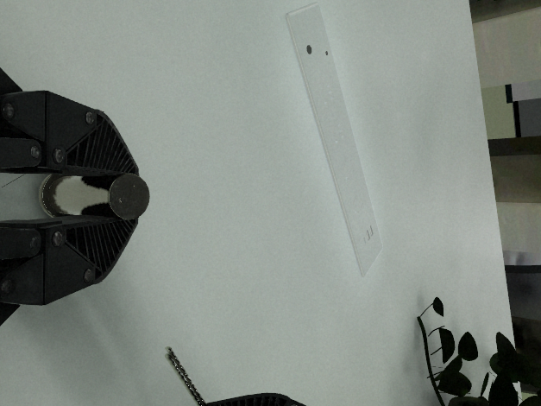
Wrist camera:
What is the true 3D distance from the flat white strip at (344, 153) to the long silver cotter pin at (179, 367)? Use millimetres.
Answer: 295
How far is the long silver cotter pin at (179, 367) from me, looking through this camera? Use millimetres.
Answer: 189
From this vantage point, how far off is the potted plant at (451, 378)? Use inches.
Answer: 20.8
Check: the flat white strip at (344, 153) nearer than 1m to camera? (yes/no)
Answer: yes
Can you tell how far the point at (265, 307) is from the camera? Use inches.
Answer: 13.3
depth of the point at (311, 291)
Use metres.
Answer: 0.389
